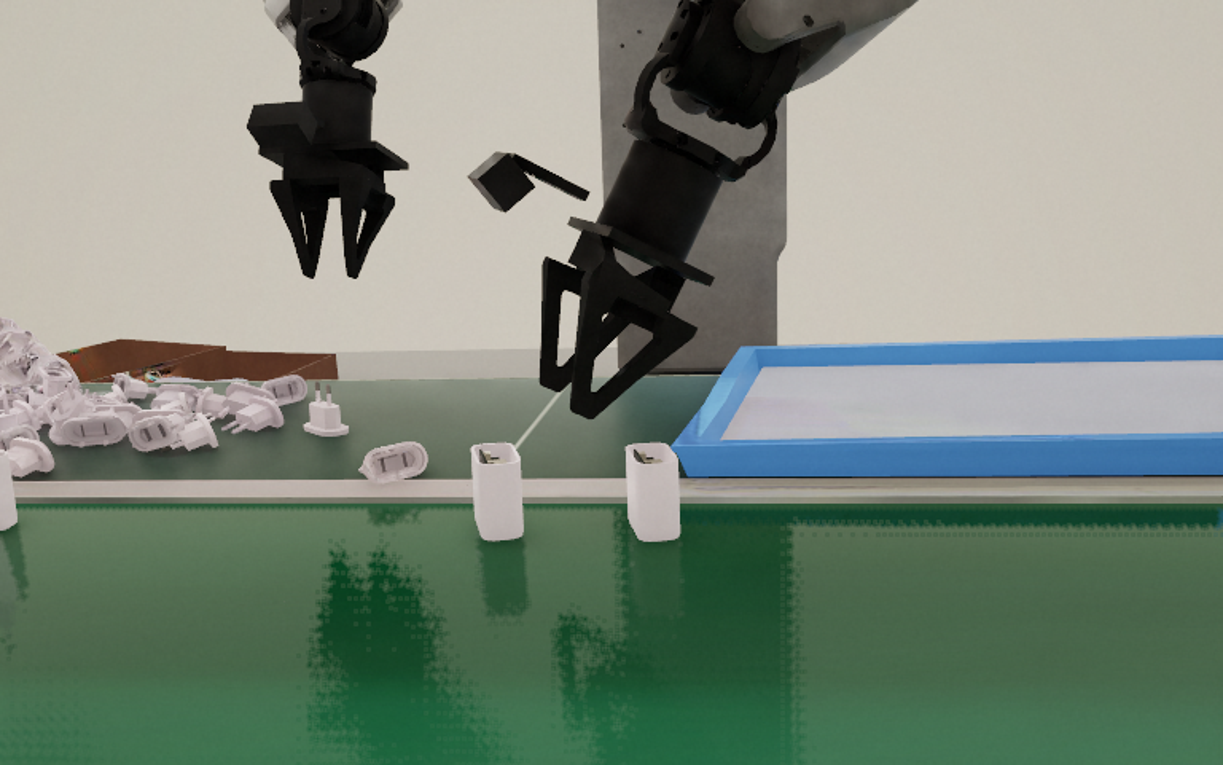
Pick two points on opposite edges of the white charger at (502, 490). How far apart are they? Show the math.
True size ≈ 3.1 cm
Endpoints: (472, 492), (522, 490)
Size in pixels = sqrt((522 - 472)^2 + (492 - 490)^2) = 50 px
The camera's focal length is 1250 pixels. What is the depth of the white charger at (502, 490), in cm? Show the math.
Depth = focal length * true size / size in pixels = 1250 * 3.1 / 50 = 77.5 cm
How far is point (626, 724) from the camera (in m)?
0.507
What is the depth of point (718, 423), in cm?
90.4
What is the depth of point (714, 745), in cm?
48.8
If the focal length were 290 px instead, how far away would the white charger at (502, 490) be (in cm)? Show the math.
Depth = focal length * true size / size in pixels = 290 * 3.1 / 50 = 18.0 cm
